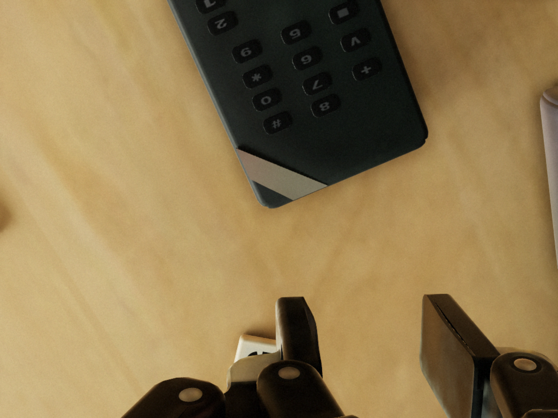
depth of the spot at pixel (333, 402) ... 4.4 inches
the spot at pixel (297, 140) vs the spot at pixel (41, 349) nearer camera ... the spot at pixel (297, 140)
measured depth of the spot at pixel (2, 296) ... 8.9 inches
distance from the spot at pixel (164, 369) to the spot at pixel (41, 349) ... 1.7 inches
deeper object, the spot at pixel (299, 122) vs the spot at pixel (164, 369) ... the spot at pixel (164, 369)
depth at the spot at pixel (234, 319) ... 9.2 inches
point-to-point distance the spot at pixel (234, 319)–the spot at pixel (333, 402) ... 4.9 inches
